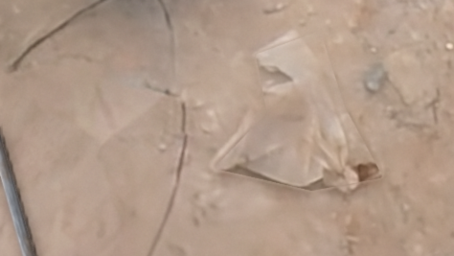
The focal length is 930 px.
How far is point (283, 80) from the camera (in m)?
0.685
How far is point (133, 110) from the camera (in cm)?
70.0
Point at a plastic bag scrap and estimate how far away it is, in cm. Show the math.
Pixel: (295, 74)
Edges: (225, 156), (343, 105)
Size in the image = sqrt((343 - 225)^2 + (156 - 105)^2) = 129 px
Physical size ≈ 9.4 cm
Distance = focal length * physical size / size in the image = 930 * 9.4 / 129 = 67.8 cm
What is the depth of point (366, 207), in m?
0.641
